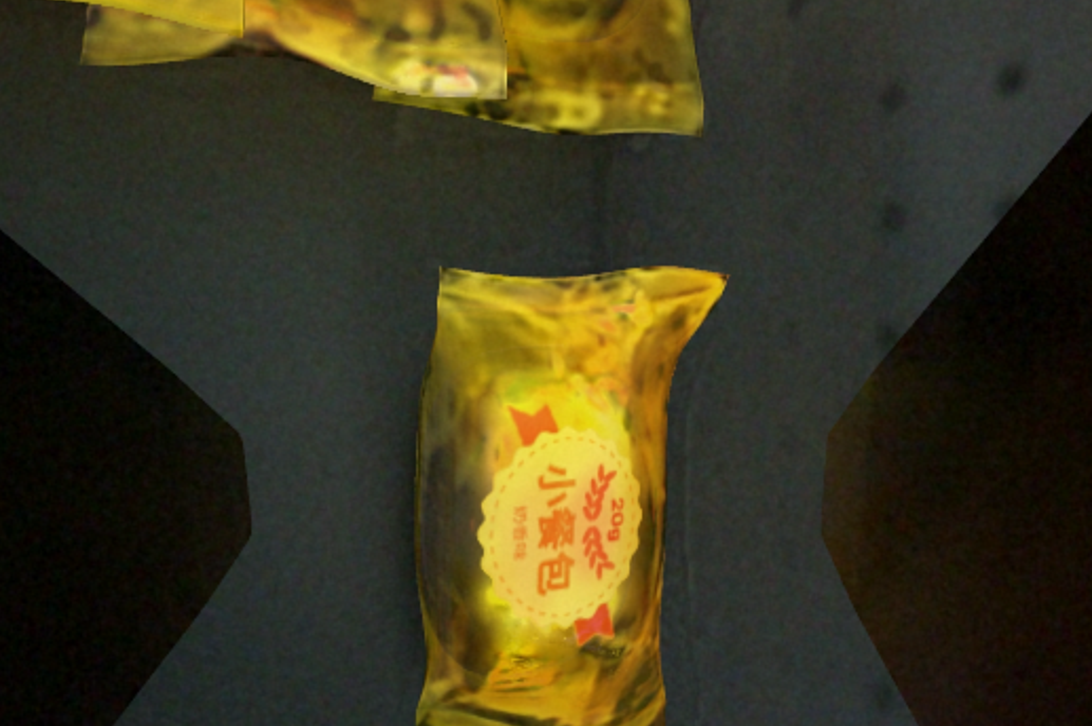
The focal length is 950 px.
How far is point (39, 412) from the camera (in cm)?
6.4
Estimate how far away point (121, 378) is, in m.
0.073
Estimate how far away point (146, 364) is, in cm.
7.7
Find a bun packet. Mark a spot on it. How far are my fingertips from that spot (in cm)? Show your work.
Where the fingertips would meet: pixel (537, 479), depth ≈ 9.9 cm
Bun packet: pixel (518, 482), depth ≈ 19.4 cm
Ahead = object depth - fingertip depth = 19.4 - 9.9 = 9.5 cm
Right of the fingertips ≈ -0.9 cm
Down from the fingertips ≈ 1.9 cm
Distance = √(ahead² + right² + down²) = √(9.5² + (-0.9)² + 1.9²) = 9.7 cm
